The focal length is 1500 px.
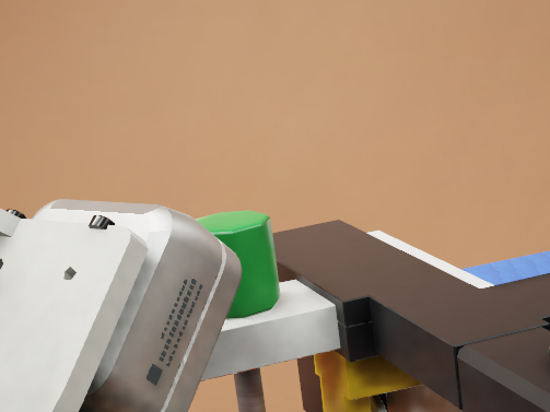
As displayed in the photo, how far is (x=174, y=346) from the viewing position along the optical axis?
0.27 meters

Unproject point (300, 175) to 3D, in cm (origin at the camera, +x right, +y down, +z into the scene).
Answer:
(1.4, -1.7, 82.7)

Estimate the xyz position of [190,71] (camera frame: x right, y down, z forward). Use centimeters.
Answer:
(-4.5, -7.2, 80.2)

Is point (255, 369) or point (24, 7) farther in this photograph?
point (24, 7)

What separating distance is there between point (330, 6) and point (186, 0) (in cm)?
7.9

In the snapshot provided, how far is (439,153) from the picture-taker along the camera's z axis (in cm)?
84.2

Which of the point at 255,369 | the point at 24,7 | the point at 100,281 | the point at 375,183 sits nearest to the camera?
the point at 100,281

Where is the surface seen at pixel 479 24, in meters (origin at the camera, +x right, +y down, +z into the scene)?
(0.114, -0.101, 0.831)

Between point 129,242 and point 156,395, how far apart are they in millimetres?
28

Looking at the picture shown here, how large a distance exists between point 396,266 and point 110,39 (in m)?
0.48

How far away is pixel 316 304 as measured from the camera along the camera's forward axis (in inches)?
12.73

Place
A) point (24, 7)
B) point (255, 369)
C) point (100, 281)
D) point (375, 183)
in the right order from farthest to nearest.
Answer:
point (375, 183) → point (24, 7) → point (255, 369) → point (100, 281)

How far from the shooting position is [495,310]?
29.6 cm

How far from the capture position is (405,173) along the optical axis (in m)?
0.84

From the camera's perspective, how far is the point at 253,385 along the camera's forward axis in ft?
1.08

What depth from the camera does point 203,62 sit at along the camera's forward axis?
802mm

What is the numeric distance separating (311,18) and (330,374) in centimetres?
49.2

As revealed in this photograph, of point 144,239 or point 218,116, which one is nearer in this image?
point 144,239

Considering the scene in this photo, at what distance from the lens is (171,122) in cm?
80.5

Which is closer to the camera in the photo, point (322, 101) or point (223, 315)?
point (223, 315)

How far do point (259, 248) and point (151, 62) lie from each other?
1.603ft

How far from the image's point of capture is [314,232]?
1.242 ft

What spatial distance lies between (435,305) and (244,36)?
1.687ft
